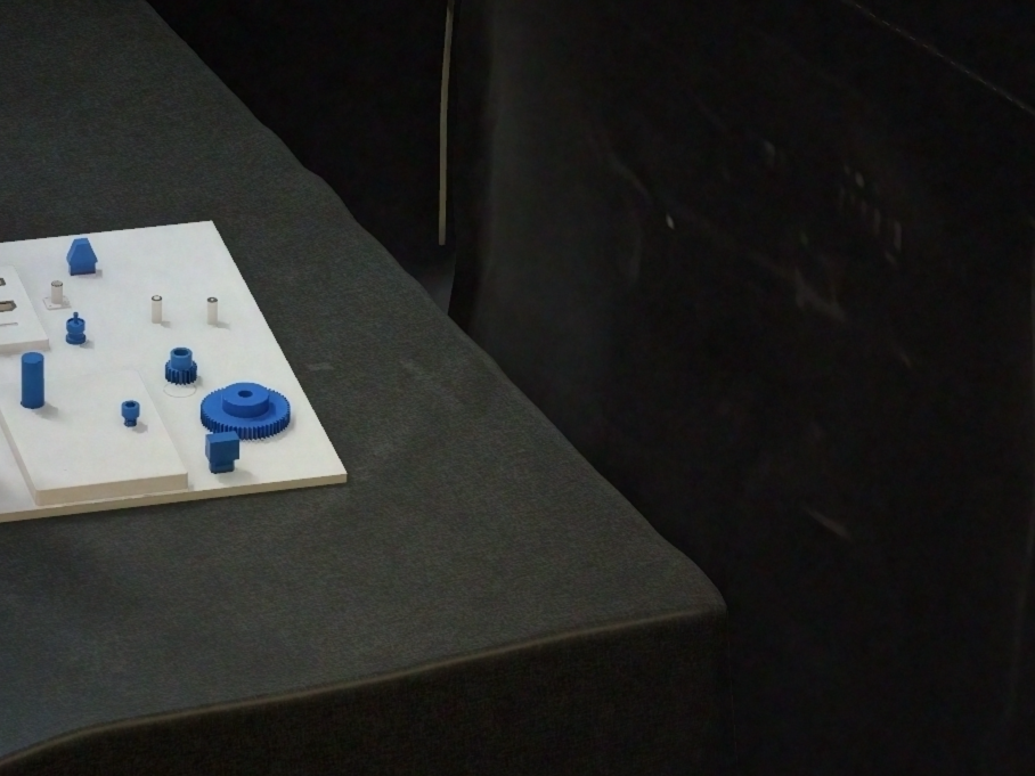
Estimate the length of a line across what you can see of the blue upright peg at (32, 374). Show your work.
Actual span ≈ 4.0 cm
Edges: (32, 352), (32, 409)
Apparent span = 409 - 352 = 57 px
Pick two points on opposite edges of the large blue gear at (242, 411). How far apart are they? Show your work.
Actual span ≈ 6.2 cm
Edges: (200, 411), (290, 411)
Apparent span = 290 - 200 = 90 px
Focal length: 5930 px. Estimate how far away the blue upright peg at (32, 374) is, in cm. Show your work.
Depth = focal length * actual span / apparent span = 5930 * 4.0 / 57 = 416.1 cm
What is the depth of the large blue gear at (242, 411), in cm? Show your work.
Depth = focal length * actual span / apparent span = 5930 * 6.2 / 90 = 408.5 cm
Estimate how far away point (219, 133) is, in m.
4.511
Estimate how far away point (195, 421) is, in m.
4.114
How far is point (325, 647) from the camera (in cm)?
387.1
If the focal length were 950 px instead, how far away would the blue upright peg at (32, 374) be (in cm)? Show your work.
Depth = focal length * actual span / apparent span = 950 * 4.0 / 57 = 66.7 cm
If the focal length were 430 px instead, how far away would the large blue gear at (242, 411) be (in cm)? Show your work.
Depth = focal length * actual span / apparent span = 430 * 6.2 / 90 = 29.6 cm
